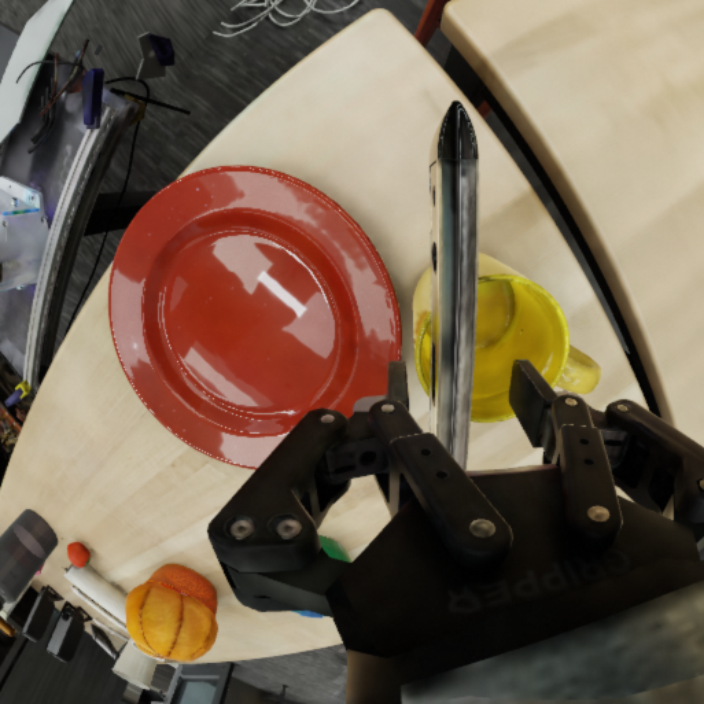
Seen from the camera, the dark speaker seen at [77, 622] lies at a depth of 65.5cm.
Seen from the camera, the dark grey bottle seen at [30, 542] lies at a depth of 47.0cm.
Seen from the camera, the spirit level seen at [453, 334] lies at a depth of 15.2cm.
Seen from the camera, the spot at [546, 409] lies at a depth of 12.2cm.
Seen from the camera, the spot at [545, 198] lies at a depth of 106.4cm.
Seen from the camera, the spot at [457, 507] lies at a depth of 7.1cm.
